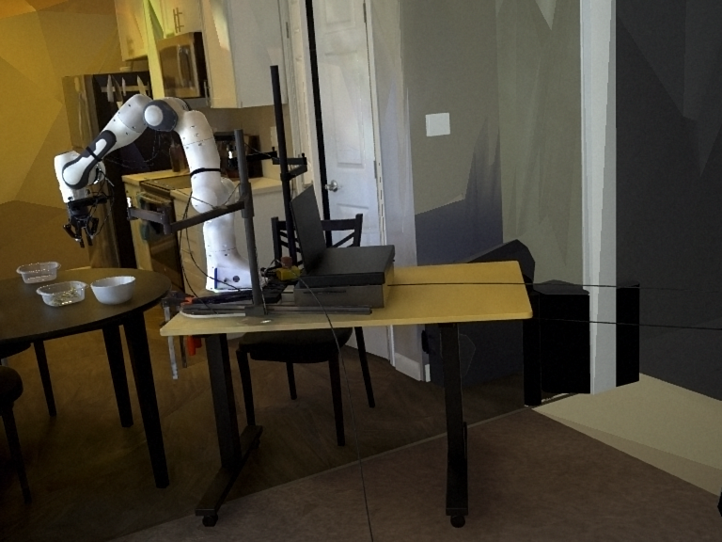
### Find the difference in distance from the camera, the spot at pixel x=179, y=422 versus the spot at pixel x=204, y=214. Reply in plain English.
Along the optical axis, the spot at pixel x=179, y=422 is offset behind the spot at pixel x=204, y=214 by 1.52 m.

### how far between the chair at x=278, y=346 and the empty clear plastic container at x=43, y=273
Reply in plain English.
The real-world distance between the chair at x=278, y=346 and the empty clear plastic container at x=43, y=273 is approximately 1.06 m.

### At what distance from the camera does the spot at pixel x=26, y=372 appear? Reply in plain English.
The photo places the spot at pixel x=26, y=372 at a depth of 4.64 m.

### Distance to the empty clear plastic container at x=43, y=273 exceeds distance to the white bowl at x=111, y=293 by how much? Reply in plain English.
Subtracting the depth of the white bowl at x=111, y=293 from that of the empty clear plastic container at x=43, y=273 gives 0.51 m.

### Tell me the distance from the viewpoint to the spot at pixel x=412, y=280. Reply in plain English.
The depth at the spot at pixel x=412, y=280 is 2.99 m.

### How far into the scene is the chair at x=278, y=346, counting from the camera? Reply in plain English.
The distance between the lens and the chair at x=278, y=346 is 3.35 m.

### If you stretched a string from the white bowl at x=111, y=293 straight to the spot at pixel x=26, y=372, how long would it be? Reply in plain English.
The straight-line distance between the white bowl at x=111, y=293 and the spot at pixel x=26, y=372 is 2.04 m.

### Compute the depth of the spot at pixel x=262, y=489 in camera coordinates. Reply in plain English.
Looking through the camera, the spot at pixel x=262, y=489 is about 3.07 m away.

